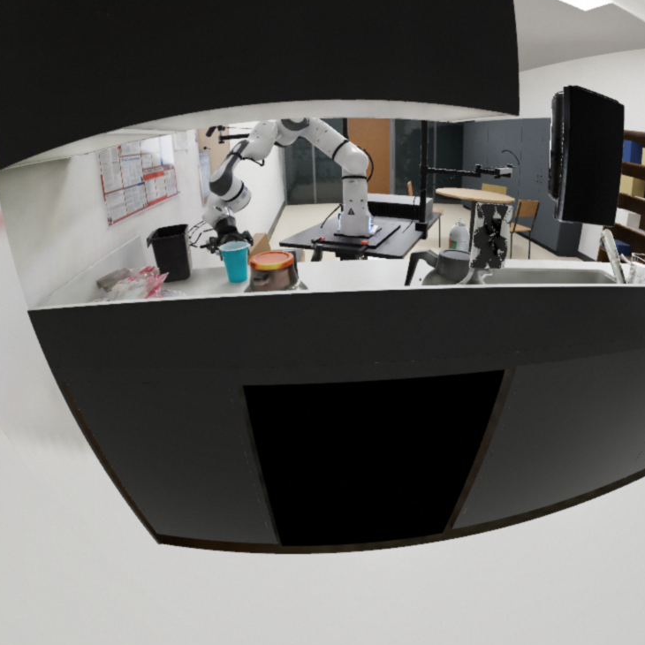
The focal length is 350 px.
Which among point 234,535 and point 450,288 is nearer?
point 450,288

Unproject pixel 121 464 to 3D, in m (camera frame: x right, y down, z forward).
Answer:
(-0.574, 0.409, 0.840)

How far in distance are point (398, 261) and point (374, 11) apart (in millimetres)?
900

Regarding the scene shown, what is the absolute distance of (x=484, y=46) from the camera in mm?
406

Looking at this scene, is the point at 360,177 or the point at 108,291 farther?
the point at 360,177

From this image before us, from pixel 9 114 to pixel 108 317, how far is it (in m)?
0.48

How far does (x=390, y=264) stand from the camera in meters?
1.19

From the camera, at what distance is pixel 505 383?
0.76 meters

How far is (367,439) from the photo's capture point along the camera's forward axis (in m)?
0.84

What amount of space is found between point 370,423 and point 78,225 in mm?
950

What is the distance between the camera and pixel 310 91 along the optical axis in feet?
1.48

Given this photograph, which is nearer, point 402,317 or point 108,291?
point 402,317

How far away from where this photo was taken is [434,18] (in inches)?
15.27

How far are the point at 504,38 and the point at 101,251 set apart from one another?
115.1 centimetres

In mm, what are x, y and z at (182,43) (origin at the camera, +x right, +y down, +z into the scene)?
(-218, -435, 398)

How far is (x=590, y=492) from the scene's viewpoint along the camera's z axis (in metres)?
1.14

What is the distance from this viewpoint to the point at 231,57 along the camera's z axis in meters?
0.42

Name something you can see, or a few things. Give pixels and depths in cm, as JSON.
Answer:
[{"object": "blue cup", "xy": [236, 261], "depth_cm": 104.3}, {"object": "black landfill bin", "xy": [172, 254], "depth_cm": 106.5}]
